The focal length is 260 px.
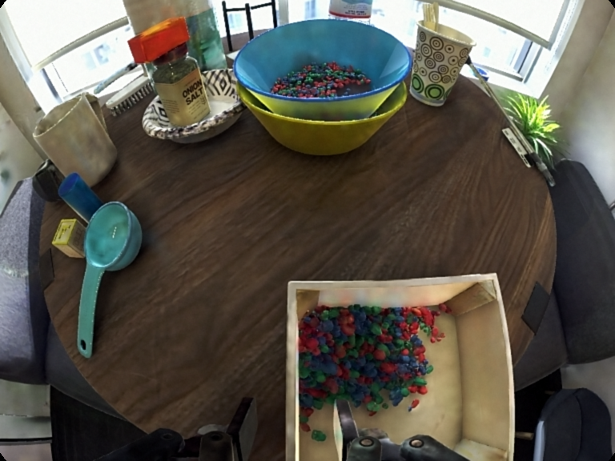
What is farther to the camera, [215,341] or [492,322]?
[215,341]

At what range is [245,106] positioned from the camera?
252 millimetres

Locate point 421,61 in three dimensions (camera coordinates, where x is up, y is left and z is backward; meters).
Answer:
(0.228, -0.153, -0.277)

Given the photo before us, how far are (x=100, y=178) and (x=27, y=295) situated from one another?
3.539 ft

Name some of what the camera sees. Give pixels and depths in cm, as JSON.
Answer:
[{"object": "yellow bowl", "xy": [331, 140], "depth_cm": 22.0}, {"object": "blue bowl", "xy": [347, 41], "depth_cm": 25.7}, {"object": "ladle", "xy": [539, 164], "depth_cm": 26.8}, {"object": "white pitcher mug", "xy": [78, 144], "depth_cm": 19.9}, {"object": "scrubbing brush", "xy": [122, 95], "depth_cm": 31.7}]

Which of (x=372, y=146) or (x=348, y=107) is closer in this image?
(x=348, y=107)

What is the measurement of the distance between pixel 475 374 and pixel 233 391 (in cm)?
17.0

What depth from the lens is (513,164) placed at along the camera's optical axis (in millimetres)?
274

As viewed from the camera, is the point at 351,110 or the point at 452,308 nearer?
the point at 452,308

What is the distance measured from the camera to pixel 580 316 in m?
0.621

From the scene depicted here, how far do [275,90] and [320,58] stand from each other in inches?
3.16

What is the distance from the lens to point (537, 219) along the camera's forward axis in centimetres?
23.0

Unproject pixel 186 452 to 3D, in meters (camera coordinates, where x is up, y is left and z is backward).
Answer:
(-0.083, 0.045, -0.065)

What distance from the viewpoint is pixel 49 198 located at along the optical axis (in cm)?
22.2

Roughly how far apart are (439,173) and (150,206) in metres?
0.309

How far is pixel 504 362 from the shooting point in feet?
0.357

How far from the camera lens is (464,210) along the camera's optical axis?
0.764ft

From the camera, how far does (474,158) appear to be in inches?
10.77
